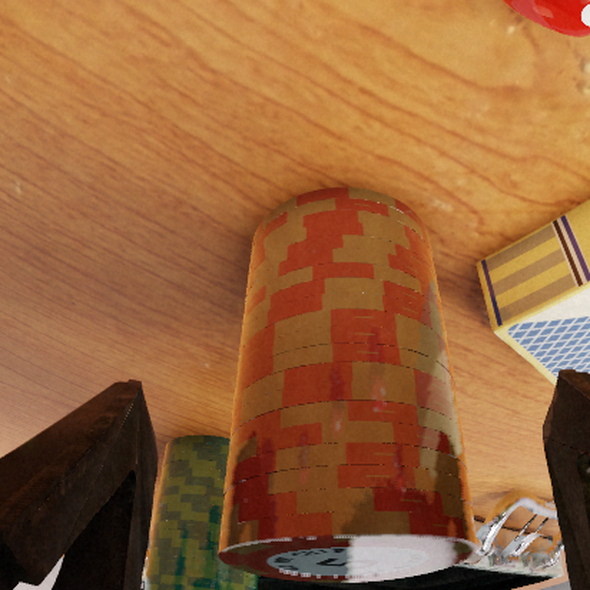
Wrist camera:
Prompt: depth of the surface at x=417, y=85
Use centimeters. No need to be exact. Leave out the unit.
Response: 9

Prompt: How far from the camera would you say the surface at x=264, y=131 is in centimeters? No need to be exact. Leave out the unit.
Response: 10

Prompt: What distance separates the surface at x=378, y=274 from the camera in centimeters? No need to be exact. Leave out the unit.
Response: 10

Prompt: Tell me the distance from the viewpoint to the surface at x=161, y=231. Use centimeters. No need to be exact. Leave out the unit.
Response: 12

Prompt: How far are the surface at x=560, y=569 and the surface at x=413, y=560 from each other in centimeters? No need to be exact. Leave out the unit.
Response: 34

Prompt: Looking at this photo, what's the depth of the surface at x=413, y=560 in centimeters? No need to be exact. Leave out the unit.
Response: 8

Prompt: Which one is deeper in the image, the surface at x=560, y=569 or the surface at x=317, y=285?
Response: surface at x=560, y=569

